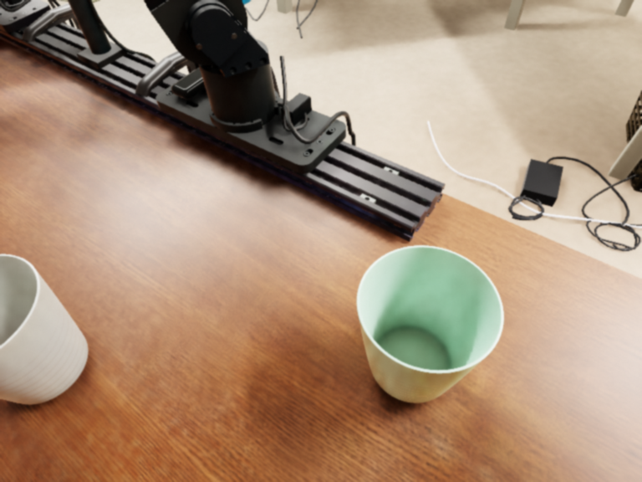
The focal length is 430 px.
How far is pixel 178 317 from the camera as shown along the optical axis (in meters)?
0.33

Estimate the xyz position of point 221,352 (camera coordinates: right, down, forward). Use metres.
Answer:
(-0.071, 0.080, 0.306)

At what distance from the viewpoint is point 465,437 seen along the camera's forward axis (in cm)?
26.4

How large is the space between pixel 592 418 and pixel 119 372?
0.31 metres

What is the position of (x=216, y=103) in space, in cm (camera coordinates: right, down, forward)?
(-9.5, -12.4, 38.6)

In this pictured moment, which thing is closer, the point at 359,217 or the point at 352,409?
the point at 352,409

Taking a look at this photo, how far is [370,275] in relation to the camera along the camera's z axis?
0.805ft

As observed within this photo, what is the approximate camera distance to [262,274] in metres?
0.34

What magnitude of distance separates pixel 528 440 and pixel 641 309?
0.14 m

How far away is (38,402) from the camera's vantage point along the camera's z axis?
28.2cm

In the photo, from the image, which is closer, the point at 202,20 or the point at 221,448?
the point at 221,448

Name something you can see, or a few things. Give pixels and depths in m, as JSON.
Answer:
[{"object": "mint green cup", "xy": [433, 297], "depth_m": 0.279}, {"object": "black cable", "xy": [127, 50], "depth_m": 0.522}]

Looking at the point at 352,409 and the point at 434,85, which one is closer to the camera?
the point at 352,409

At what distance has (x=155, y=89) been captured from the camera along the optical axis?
0.48 meters

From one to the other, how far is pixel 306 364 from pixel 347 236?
11.7 cm

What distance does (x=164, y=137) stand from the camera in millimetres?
459

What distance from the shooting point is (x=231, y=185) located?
0.41 m

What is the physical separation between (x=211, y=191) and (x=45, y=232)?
151 millimetres
